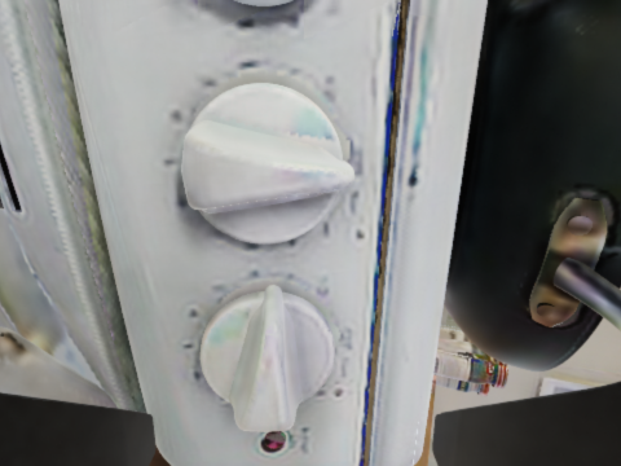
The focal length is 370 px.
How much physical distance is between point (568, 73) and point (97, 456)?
186 mm

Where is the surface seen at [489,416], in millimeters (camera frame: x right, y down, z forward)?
(33, 34, 70)

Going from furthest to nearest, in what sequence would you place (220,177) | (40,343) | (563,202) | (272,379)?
(40,343)
(563,202)
(272,379)
(220,177)

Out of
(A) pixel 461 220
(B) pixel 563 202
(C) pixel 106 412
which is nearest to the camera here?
(C) pixel 106 412

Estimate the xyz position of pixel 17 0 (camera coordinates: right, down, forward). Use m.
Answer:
(-0.092, -0.073, 0.116)

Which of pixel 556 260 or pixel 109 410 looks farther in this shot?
pixel 556 260

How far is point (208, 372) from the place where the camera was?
13.7cm

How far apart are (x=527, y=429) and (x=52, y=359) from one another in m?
0.173

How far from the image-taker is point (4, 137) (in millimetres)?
133

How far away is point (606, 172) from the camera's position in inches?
5.31

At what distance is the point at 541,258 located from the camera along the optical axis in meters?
0.157

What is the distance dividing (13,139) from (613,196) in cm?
21.6

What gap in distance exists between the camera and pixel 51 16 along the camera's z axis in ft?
0.413

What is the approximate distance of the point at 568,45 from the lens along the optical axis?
0.141m

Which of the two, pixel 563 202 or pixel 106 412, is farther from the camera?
pixel 563 202

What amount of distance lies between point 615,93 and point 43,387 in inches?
9.43

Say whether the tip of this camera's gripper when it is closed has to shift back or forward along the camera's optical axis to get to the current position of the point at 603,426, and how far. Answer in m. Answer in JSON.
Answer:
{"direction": "back", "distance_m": 0.055}

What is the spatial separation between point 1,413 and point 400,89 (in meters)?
0.125

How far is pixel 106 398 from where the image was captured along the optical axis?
0.586 ft

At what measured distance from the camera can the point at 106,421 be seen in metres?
0.076

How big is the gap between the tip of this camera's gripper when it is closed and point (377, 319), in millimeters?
63

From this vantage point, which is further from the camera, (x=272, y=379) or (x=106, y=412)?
(x=272, y=379)

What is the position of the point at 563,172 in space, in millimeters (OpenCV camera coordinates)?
(96, -23, 143)

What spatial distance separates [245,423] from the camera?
4.94 inches

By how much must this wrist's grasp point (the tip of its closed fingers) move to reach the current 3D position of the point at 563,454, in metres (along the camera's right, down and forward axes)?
(0.039, -0.022, -0.048)

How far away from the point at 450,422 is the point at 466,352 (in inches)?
16.22

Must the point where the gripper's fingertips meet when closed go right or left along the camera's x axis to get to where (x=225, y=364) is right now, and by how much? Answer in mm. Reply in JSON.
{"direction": "left", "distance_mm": 27}
